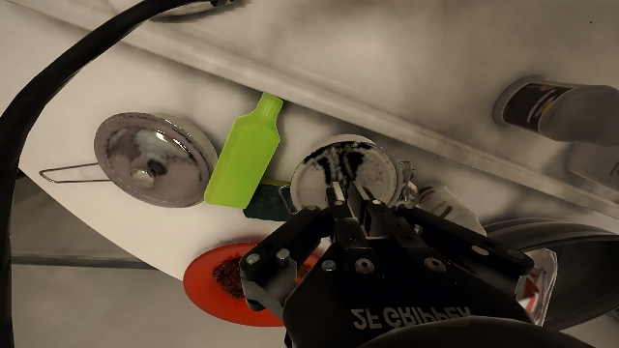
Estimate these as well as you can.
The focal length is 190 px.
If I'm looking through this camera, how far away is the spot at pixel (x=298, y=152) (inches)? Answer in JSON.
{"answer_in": 7.8}

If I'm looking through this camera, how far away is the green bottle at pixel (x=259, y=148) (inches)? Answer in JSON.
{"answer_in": 6.6}

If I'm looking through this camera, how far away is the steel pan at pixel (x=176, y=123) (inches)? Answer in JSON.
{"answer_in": 6.4}

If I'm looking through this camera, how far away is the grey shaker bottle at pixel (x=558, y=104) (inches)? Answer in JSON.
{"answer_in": 5.1}

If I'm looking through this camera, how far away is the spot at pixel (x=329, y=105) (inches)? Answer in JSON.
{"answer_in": 5.6}

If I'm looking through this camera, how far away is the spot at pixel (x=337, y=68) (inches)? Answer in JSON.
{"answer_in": 6.0}

